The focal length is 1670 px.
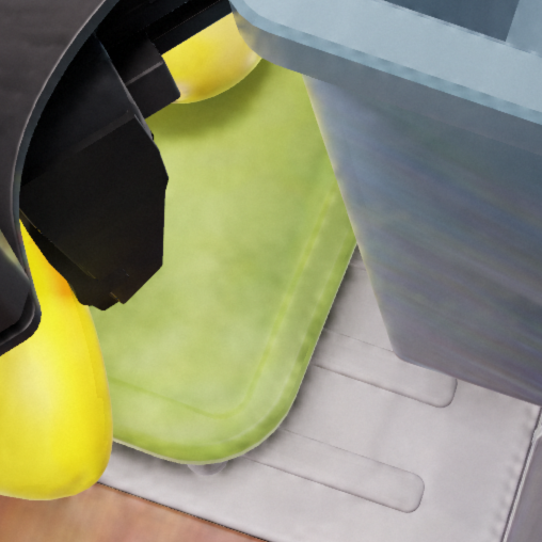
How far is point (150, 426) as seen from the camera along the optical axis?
258 mm

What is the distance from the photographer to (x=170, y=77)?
170 mm

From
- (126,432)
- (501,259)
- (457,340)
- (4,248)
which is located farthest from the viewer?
(126,432)

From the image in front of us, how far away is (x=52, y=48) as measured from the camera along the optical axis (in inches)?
5.70

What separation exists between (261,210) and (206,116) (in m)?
0.02

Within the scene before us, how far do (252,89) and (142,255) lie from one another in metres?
0.09

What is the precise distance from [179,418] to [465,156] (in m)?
0.14

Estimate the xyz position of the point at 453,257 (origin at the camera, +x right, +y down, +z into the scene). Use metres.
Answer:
(0.017, -0.001, 0.158)

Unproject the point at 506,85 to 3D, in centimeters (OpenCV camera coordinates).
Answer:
(1.5, -1.2, 10.6)

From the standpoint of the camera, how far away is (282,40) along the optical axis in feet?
0.35

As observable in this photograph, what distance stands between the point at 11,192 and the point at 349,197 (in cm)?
3.1

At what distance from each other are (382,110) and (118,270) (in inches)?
2.96

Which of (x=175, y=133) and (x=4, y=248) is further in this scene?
(x=175, y=133)

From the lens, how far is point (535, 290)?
16.0cm

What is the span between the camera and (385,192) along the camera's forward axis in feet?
0.47

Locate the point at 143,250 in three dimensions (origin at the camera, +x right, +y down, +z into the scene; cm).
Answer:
(-1.5, -0.2, 19.1)

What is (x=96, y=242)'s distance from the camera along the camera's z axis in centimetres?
18.1

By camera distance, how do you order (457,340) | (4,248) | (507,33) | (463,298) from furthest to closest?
(507,33)
(457,340)
(463,298)
(4,248)

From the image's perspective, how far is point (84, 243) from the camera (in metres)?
0.18

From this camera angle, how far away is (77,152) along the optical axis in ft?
0.53

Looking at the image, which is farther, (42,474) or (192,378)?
(192,378)

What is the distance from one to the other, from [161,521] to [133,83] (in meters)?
0.11

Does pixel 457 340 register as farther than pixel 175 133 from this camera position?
No
